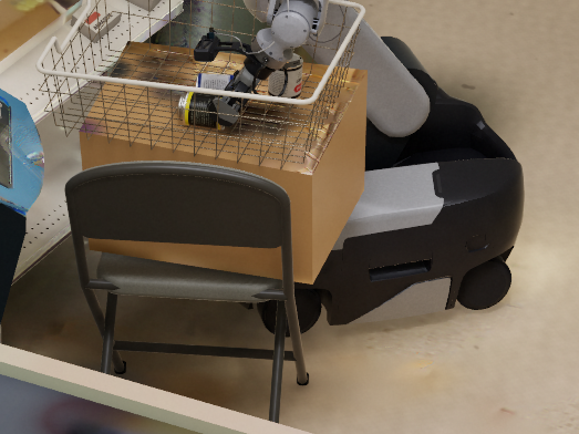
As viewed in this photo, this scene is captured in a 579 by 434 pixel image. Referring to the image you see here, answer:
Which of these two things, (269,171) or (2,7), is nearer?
(269,171)

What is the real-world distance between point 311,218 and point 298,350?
0.477 m

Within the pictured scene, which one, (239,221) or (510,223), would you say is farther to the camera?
(510,223)

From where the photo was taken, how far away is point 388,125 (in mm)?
4779

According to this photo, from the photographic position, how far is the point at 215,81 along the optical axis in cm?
417.7

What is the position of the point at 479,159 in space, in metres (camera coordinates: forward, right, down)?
(4.841, 0.435, -0.130)

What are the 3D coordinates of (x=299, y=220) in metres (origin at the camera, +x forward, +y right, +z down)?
(4.093, 0.019, 0.008)

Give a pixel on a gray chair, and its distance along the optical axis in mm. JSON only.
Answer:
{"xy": [192, 197], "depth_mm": 3982}

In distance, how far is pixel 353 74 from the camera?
436.0 cm

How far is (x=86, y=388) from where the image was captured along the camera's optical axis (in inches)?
125.85

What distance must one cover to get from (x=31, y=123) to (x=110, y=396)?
43.35 inches

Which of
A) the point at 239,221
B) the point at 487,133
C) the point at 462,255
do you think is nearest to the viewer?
the point at 239,221

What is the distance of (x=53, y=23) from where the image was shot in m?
5.051

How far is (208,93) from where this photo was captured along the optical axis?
3.945 metres

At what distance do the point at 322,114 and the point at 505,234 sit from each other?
78.2cm

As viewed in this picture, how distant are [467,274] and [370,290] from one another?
0.862 ft

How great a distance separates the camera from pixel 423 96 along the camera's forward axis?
4774 millimetres

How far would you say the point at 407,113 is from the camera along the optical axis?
477.9 centimetres

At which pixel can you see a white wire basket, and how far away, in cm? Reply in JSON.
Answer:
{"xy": [311, 99], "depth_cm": 392.1}
